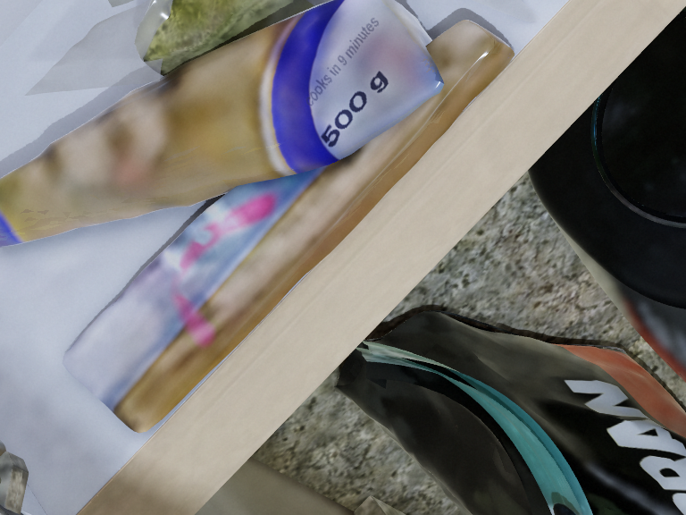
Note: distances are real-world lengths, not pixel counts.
Measured point to point, the spot at pixel (29, 204) and the spot at pixel (288, 111) are 17 cm apart.
From the viewpoint of this photo, the spot at pixel (247, 270) is 123 cm away.
The distance between the lens and the spot at pixel (288, 111) is 123 cm.
The depth of the spot at pixel (261, 191) is 125 cm.
The spot at pixel (645, 229) and the spot at pixel (125, 479) differ in depth, and the closer of them is the spot at pixel (125, 479).
The distance from the spot at pixel (645, 229) to the spot at pixel (125, 479) is 42 cm.
From the viewpoint of this photo, the spot at pixel (29, 204) is 132 cm away.
